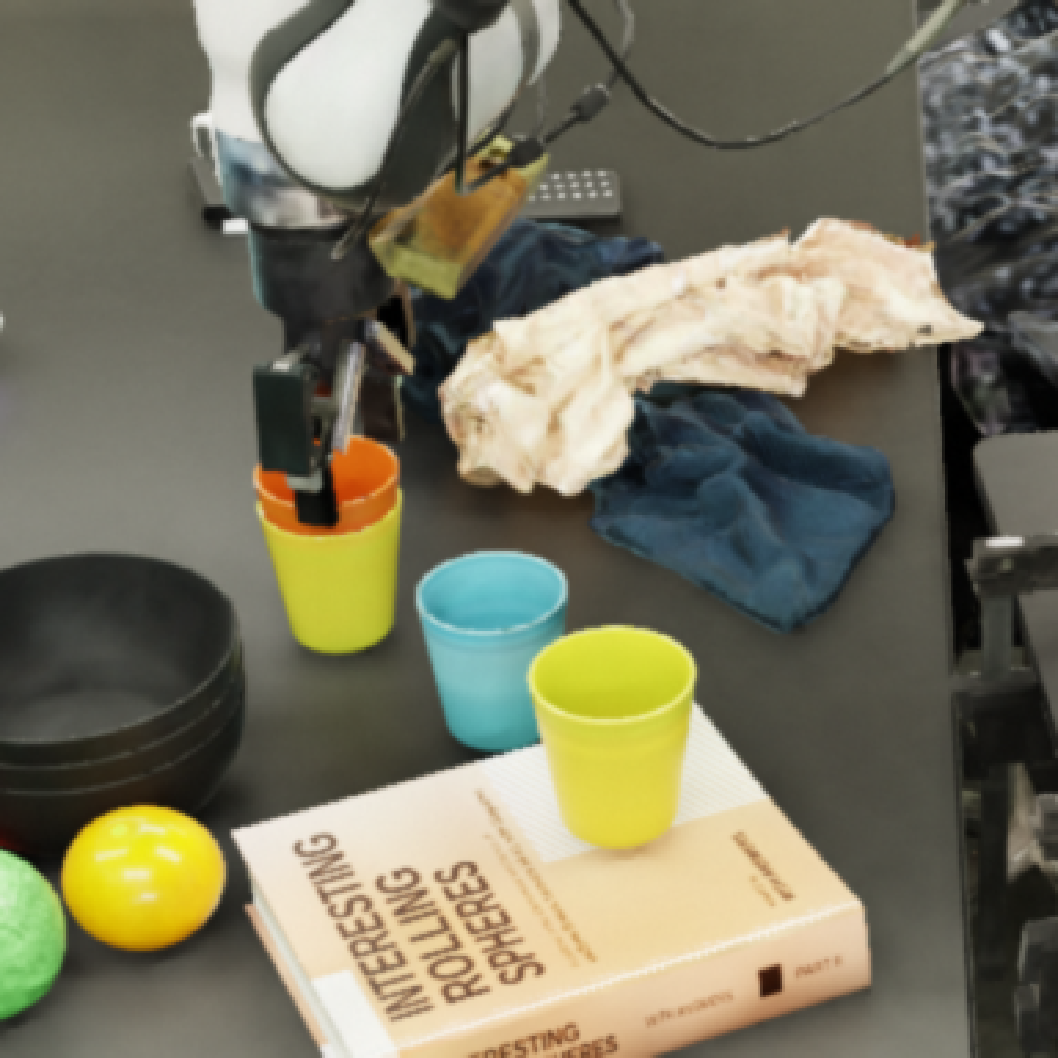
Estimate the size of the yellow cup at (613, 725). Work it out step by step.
True size ≈ 10.5 cm
Edges: (613, 626), (613, 847)
Apparent size = 847 - 626 = 221 px
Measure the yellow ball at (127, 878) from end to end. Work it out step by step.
True size ≈ 7.6 cm
Edges: (64, 878), (225, 878)
Apparent size = 225 - 64 = 161 px
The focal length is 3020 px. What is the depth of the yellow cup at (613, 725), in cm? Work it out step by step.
Depth = focal length · true size / apparent size = 3020 · 10.5 / 221 = 143.5 cm
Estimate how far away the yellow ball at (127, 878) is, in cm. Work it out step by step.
Depth = focal length · true size / apparent size = 3020 · 7.6 / 161 = 142.6 cm
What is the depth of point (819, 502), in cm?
172.5
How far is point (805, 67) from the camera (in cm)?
231.5
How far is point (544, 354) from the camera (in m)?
1.784
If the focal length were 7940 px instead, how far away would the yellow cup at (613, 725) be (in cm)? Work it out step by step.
Depth = focal length · true size / apparent size = 7940 · 10.5 / 221 = 377.2 cm
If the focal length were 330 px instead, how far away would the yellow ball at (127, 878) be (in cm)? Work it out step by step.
Depth = focal length · true size / apparent size = 330 · 7.6 / 161 = 15.6 cm
